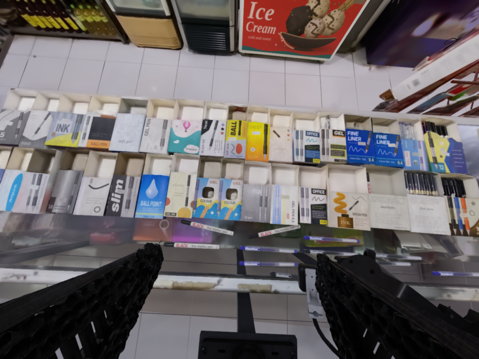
How far must I push the gripper forward so the fingertips line up with the blue pen box at (159, 183), in meters? Return JSON. Answer: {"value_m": 0.283}
How far must I push the gripper forward so the fingertips line up with the spot at (283, 221), in meters? Return JSON. Answer: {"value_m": 0.253}
How far must I push the gripper forward so the fingertips line up with the white marker at (209, 246), in meters? Return JSON. Answer: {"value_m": 0.230}
